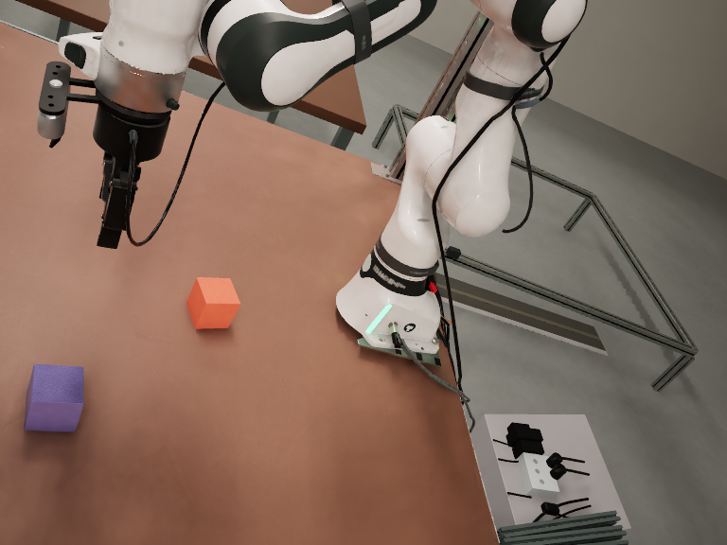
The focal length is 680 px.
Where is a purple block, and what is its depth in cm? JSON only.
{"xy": [48, 392], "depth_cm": 83.7}
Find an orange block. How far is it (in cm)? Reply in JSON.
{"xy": [220, 304], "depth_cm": 109.4}
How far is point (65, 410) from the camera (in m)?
0.846
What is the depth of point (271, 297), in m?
1.258
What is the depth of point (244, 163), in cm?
157.7
